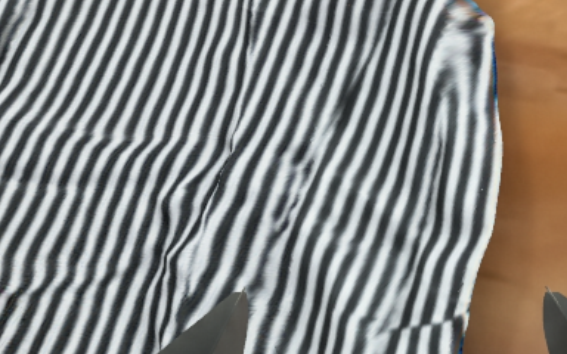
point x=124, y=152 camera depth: 278 mm
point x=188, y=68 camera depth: 296 mm
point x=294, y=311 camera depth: 247 mm
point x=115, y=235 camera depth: 267 mm
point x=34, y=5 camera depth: 316 mm
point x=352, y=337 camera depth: 230 mm
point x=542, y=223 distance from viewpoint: 253 mm
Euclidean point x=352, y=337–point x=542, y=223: 78 mm
